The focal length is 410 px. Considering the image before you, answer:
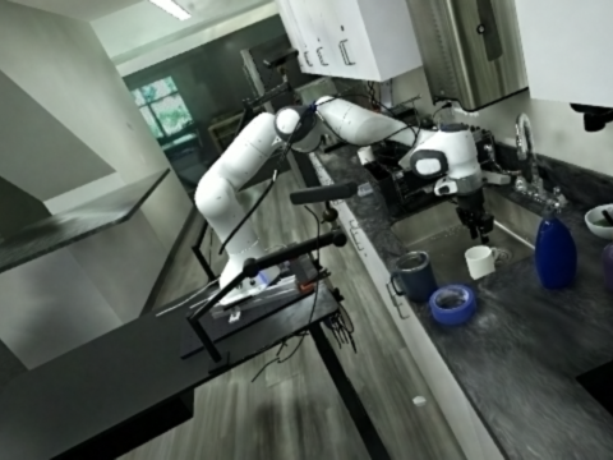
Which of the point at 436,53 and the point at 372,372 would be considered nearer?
the point at 436,53

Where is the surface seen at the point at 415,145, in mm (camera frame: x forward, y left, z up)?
(1215, -329, 255)

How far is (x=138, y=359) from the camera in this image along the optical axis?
4.639 feet

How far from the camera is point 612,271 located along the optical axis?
2.604 ft

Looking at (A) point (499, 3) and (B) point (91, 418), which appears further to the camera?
(B) point (91, 418)

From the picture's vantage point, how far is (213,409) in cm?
238.4

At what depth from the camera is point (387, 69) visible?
154.7 cm

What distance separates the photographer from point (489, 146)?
142.7 centimetres

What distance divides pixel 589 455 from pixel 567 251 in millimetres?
423

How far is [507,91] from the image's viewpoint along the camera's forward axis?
1206 mm

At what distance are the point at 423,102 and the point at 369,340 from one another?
1353mm

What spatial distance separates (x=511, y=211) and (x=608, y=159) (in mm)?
389

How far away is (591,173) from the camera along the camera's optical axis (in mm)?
1070

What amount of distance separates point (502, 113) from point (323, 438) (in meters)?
1.582

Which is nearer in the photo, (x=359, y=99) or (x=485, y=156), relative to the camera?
(x=485, y=156)

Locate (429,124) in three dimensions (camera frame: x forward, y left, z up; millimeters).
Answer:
(2002, -614, 523)

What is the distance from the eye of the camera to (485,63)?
46.06 inches
